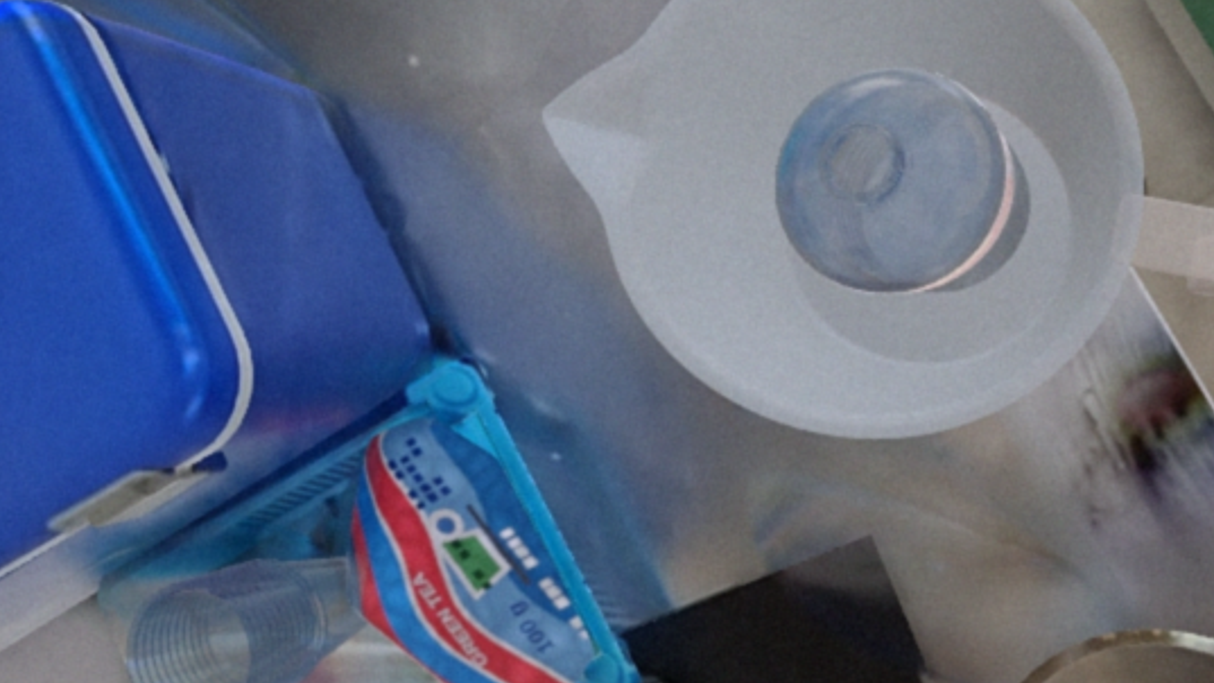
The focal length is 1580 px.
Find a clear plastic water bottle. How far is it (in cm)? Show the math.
Location: (928, 179)
Edge pixels: (903, 67), (903, 293)
Size in pixels = 293 - 67 = 226 px
Actual size ≈ 8.7 cm
Depth = focal length × actual size / size in pixels = 1580 × 8.7 / 226 = 60.8 cm
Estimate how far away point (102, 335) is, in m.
0.64
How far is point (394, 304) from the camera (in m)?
0.86
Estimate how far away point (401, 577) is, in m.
0.83
